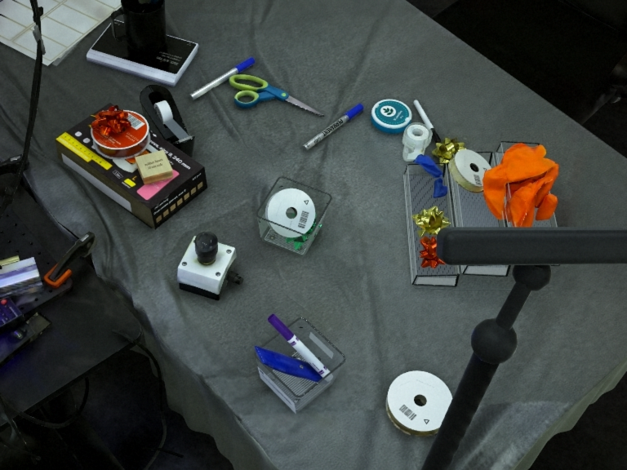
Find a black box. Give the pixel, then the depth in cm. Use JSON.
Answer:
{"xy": [128, 179], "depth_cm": 150.5}

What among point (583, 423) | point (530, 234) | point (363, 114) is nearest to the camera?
point (530, 234)

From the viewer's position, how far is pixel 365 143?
168.2 cm

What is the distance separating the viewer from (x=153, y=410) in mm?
2092

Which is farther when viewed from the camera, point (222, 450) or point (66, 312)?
point (222, 450)

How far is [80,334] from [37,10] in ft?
1.78

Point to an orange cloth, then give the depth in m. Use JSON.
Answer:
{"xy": [524, 166], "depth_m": 1.490}

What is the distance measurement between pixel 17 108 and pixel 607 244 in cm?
124.2

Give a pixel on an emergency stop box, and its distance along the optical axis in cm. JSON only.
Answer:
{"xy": [208, 272], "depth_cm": 140.3}

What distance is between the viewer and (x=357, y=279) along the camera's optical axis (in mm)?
1483

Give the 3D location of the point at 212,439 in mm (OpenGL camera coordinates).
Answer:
(-235, -477, -2057)

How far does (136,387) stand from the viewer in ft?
6.97

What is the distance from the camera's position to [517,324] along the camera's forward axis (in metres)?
1.45

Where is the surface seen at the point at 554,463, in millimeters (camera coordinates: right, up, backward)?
(569, -538, -2083)

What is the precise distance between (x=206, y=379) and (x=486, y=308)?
0.48 m

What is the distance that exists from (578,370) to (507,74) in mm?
695

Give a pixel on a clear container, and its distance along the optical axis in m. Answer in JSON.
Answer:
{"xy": [287, 237], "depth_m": 1.466}

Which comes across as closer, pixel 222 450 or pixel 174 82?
pixel 222 450

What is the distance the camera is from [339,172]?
1630mm

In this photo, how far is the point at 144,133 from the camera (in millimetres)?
1537

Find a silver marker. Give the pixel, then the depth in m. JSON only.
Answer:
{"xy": [192, 95], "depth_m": 1.708}

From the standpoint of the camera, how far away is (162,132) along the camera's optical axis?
63.05 inches
